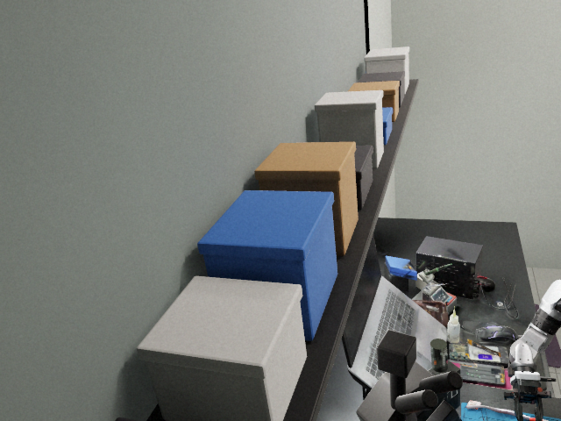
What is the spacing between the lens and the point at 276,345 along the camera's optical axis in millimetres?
508

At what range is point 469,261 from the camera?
64.59 inches

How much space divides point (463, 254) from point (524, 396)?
0.608 meters

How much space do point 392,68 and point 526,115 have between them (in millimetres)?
1258

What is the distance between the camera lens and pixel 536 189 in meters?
2.777

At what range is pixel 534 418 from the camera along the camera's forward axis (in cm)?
121.4

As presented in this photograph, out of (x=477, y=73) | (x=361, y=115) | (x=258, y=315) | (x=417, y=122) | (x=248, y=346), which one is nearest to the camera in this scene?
(x=248, y=346)

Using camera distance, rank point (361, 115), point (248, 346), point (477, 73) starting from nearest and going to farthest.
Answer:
1. point (248, 346)
2. point (361, 115)
3. point (477, 73)

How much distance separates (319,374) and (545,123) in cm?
251.1

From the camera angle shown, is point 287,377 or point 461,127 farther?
point 461,127

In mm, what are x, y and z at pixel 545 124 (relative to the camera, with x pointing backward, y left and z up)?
(-2612, -1412, 455)

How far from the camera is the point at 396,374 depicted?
89.2 centimetres

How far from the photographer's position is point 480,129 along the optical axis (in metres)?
2.724

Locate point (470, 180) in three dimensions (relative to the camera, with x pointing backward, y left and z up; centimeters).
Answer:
(-287.0, -111.0, 17.7)

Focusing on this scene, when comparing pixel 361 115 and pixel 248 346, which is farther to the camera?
pixel 361 115

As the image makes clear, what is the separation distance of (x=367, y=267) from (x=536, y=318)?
17.17 inches

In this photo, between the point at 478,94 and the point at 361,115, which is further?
the point at 478,94

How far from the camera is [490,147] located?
2752 mm

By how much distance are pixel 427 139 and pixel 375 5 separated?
976 millimetres

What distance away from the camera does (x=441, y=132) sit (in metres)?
2.796

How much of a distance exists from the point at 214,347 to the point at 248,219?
0.722 ft

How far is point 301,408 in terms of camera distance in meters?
0.563

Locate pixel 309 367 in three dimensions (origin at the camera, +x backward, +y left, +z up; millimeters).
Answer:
(-618, -37, -198)
